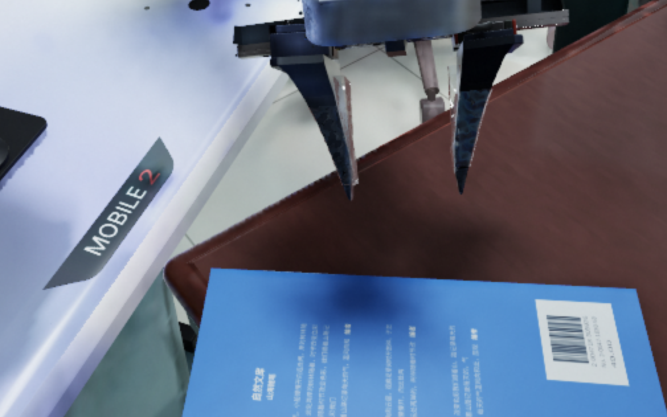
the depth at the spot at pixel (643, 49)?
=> 66.9cm
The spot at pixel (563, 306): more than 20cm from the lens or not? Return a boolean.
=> True
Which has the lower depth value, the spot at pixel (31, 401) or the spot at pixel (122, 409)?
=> The spot at pixel (31, 401)
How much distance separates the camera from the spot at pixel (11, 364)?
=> 53.0cm
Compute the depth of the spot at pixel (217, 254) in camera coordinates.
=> 56.2cm
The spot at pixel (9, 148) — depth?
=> 64.2cm
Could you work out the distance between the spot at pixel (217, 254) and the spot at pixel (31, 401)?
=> 14.1cm
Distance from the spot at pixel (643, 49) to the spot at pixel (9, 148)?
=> 46.5cm
